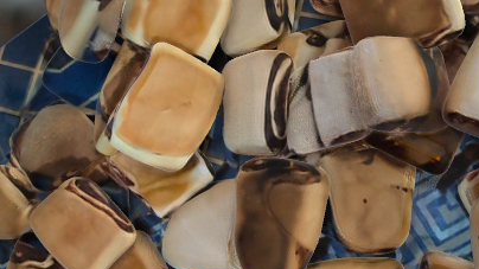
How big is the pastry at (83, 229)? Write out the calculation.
True size ≈ 10.6 cm
Edges: (51, 193), (113, 262)
Size in pixels = √((113 − 51)² + (262 − 193)²) = 93 px
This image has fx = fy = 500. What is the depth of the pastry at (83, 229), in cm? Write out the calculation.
Distance = focal length × true size / size in pixels = 500 × 10.6 / 93 = 57.0 cm
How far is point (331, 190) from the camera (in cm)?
50.0
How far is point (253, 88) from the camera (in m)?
0.512
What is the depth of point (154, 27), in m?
0.542
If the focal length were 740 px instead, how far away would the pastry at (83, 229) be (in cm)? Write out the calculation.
Distance = focal length × true size / size in pixels = 740 × 10.6 / 93 = 84.3 cm
